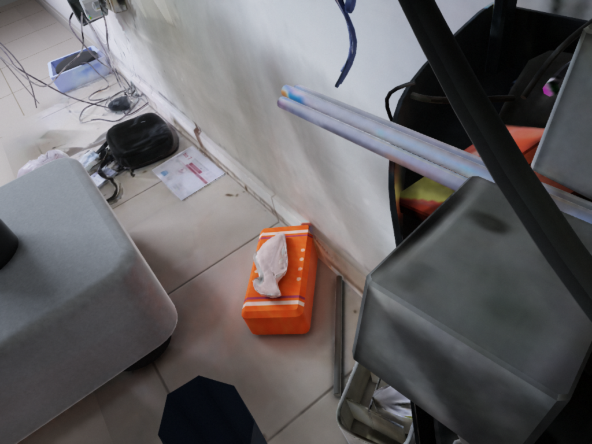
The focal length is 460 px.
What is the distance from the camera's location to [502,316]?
12.1 cm

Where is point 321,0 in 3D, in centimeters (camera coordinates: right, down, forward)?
(3.0, -25.8, 53.6)

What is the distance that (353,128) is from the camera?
255 millimetres

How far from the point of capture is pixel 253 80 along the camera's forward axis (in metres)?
0.822

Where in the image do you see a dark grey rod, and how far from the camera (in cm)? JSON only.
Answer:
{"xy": [337, 391], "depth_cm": 76.5}

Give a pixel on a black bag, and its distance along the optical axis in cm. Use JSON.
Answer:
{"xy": [141, 143], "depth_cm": 141.1}

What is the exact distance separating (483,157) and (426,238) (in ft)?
0.172

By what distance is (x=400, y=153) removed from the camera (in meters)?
0.231

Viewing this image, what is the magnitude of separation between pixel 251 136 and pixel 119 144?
63.5 cm

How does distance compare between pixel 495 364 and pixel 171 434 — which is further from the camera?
pixel 495 364

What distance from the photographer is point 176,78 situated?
1.248 m

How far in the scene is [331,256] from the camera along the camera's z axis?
3.030 ft

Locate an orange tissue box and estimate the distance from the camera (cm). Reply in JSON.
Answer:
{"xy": [274, 298], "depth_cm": 84.7}

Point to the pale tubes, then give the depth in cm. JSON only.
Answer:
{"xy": [358, 118], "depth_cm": 25.7}

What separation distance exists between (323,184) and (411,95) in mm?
518

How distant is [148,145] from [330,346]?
87.2 centimetres

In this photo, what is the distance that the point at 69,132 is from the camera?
1679 mm

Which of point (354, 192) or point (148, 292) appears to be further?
point (148, 292)

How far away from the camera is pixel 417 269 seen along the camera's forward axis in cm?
13.3

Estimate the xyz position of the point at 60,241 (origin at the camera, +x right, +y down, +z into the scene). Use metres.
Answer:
(-0.418, 0.034, 0.819)

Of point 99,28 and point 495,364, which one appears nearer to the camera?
point 495,364
